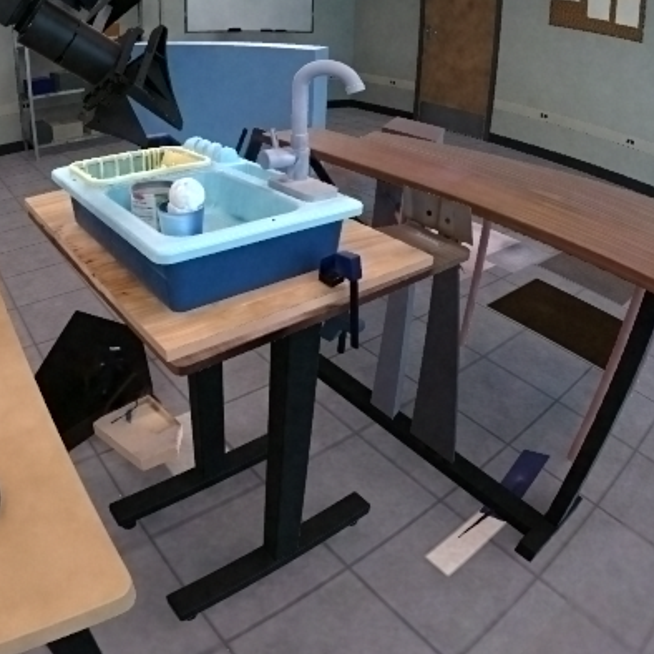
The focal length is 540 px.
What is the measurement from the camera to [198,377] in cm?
100.6

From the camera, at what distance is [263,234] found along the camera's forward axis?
0.537 m

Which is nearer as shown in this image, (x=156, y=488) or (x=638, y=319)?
(x=638, y=319)

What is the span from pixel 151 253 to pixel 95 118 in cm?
21.1

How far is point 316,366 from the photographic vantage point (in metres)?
0.782

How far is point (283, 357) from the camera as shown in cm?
74.2

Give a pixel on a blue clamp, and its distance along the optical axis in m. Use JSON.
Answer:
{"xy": [332, 327], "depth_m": 0.641}

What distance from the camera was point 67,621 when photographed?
0.900 feet

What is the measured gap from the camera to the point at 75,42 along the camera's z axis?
457 millimetres

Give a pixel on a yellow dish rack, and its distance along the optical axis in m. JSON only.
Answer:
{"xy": [180, 161], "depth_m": 0.762}

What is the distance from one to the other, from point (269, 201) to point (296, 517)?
0.594m

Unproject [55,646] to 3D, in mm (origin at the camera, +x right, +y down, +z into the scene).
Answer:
(-190, 240, 311)

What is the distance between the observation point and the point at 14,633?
254 mm

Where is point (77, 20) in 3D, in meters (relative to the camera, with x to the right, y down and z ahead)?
(-0.252, -0.324, 0.455)

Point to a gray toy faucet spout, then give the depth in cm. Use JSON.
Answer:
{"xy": [311, 68], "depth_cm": 57.7}

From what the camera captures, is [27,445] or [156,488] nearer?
[27,445]

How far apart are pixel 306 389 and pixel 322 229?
10.61 inches

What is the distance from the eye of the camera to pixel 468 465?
1.301m

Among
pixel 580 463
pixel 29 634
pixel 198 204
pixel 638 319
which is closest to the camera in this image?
pixel 29 634

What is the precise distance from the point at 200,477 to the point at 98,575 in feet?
2.902

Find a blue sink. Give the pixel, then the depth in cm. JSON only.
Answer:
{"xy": [223, 261], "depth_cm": 54.0}
